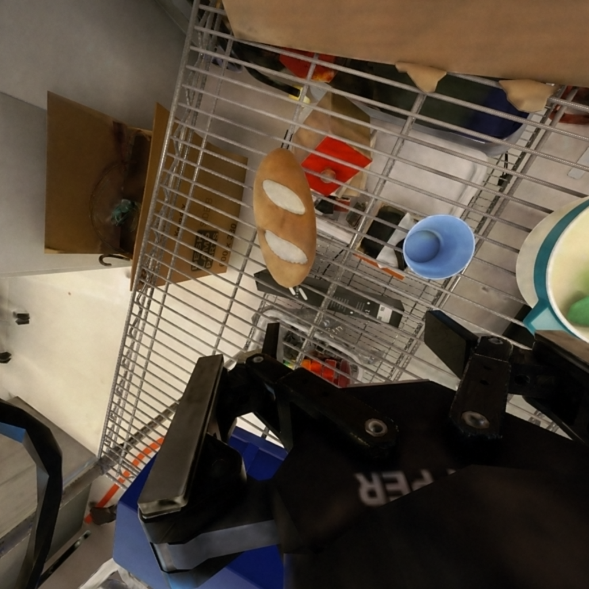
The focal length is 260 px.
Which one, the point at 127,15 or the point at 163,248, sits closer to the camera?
the point at 163,248

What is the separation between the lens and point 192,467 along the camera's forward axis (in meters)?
0.06

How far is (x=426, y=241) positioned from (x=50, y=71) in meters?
0.99

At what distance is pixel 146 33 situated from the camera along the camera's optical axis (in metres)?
0.81

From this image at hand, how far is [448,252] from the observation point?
0.24 m

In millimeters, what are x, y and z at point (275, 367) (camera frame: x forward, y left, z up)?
(104, 7, -29)

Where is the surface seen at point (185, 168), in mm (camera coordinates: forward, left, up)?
(778, 326, 378)

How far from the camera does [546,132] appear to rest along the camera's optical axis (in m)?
0.23

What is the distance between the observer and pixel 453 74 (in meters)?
0.24

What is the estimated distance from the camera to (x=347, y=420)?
7.1 centimetres

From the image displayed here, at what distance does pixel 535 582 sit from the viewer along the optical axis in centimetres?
2.7

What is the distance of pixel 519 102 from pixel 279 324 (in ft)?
0.92

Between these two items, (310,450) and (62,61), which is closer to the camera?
(310,450)

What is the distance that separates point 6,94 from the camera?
61.0cm

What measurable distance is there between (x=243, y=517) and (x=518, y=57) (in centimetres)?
34.1

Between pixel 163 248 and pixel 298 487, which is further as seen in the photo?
pixel 163 248

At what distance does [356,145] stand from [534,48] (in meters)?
0.14
